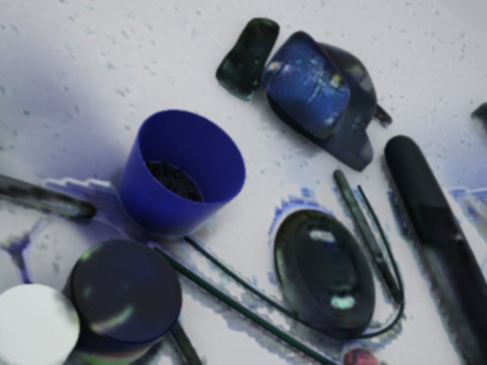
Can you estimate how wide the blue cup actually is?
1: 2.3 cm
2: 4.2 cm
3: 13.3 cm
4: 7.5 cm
4
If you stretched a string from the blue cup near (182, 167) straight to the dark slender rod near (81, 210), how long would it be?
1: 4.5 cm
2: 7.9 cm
2
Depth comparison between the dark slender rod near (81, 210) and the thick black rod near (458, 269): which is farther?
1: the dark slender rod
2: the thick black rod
2
